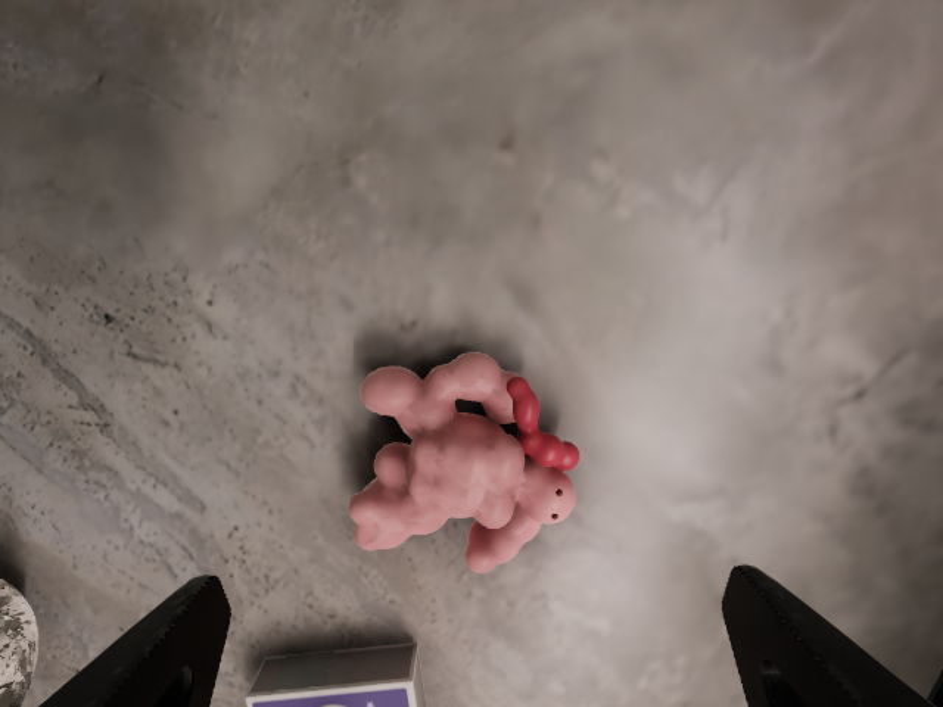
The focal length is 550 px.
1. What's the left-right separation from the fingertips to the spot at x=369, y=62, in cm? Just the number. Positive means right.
-2.9
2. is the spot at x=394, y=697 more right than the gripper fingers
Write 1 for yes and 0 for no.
0
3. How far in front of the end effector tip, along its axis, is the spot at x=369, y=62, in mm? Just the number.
116
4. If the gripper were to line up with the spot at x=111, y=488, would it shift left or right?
left
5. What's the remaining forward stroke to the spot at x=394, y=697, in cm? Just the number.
3.5
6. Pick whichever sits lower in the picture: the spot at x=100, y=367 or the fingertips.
the fingertips
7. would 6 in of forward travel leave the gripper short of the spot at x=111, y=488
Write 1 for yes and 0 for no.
0
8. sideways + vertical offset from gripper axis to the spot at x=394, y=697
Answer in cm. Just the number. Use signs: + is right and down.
(-2.5, 10.1)
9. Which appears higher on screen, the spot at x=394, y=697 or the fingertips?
the fingertips
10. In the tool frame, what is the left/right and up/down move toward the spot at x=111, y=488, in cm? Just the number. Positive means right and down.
(-12.0, 4.7)
